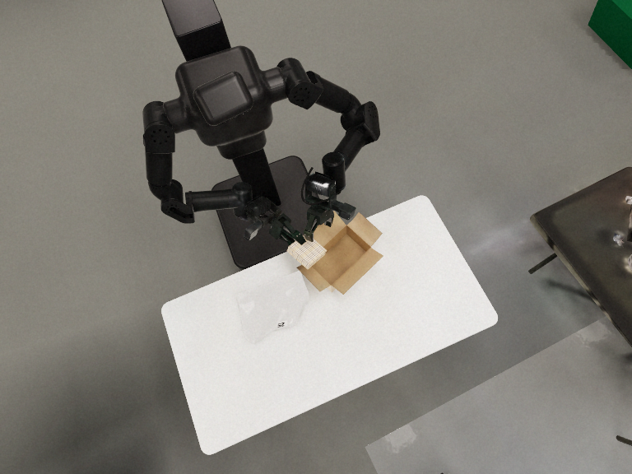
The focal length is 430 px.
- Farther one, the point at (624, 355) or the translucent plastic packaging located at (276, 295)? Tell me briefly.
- Looks like the point at (624, 355).
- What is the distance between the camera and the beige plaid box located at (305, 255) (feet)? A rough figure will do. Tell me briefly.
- Depth: 5 feet.
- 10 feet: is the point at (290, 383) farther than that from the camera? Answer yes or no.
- no
